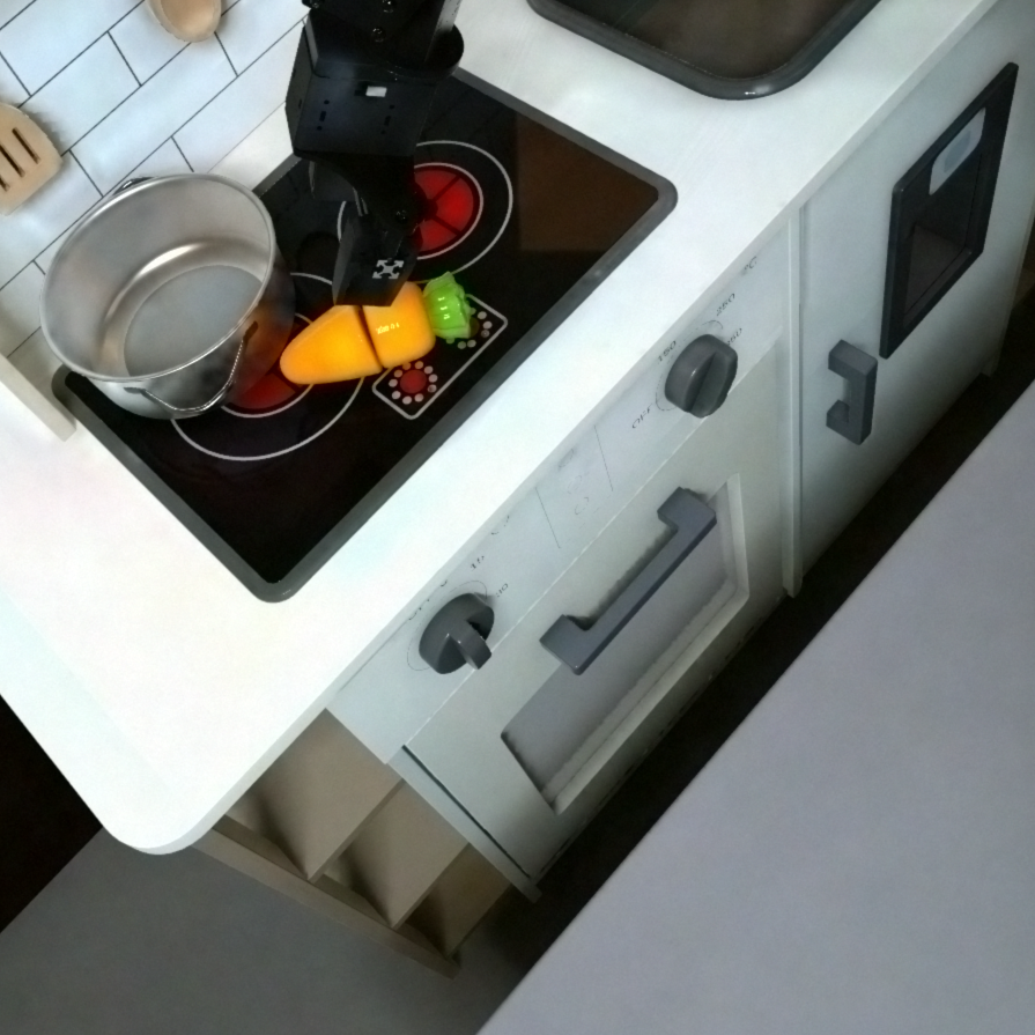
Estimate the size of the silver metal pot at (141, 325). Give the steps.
True span ~ 11.8 cm
Edge pixels: (101, 390), (252, 192)
Apparent span = sqrt((252 - 101)**2 + (390 - 192)**2) = 249 px
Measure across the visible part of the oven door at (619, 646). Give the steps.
True span ~ 29.5 cm
Edge pixels: (468, 811), (779, 473)
Apparent span = sqrt((779 - 468)**2 + (811 - 473)**2) = 459 px
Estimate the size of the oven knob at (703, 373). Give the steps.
True span ~ 3.9 cm
Edge pixels: (682, 410), (723, 341)
Apparent span = sqrt((723 - 682)**2 + (410 - 341)**2) = 80 px
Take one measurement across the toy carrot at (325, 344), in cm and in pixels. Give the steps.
True span ~ 3.0 cm
Edge pixels: (319, 316), (335, 381)
Apparent span = sqrt((335 - 319)**2 + (381 - 316)**2) = 67 px
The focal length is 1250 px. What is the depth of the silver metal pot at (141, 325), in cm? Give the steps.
Distance from the camera = focal length * true span / apparent span = 1250 * 11.8 / 249 = 59.2 cm
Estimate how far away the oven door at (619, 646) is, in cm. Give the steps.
Distance from the camera = focal length * true span / apparent span = 1250 * 29.5 / 459 = 80.3 cm
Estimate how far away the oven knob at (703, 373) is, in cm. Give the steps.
Distance from the camera = focal length * true span / apparent span = 1250 * 3.9 / 80 = 60.9 cm
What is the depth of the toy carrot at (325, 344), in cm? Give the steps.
Distance from the camera = focal length * true span / apparent span = 1250 * 3.0 / 67 = 56.0 cm
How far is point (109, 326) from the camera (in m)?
0.644
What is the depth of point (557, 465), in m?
0.579
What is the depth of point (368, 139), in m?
0.453
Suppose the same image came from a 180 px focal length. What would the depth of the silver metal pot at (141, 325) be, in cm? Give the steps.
Distance from the camera = focal length * true span / apparent span = 180 * 11.8 / 249 = 8.5 cm
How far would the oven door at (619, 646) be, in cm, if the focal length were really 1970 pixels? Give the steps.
Distance from the camera = focal length * true span / apparent span = 1970 * 29.5 / 459 = 126.6 cm
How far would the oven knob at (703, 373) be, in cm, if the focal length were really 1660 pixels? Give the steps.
Distance from the camera = focal length * true span / apparent span = 1660 * 3.9 / 80 = 80.9 cm
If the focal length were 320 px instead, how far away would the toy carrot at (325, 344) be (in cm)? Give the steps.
Distance from the camera = focal length * true span / apparent span = 320 * 3.0 / 67 = 14.3 cm
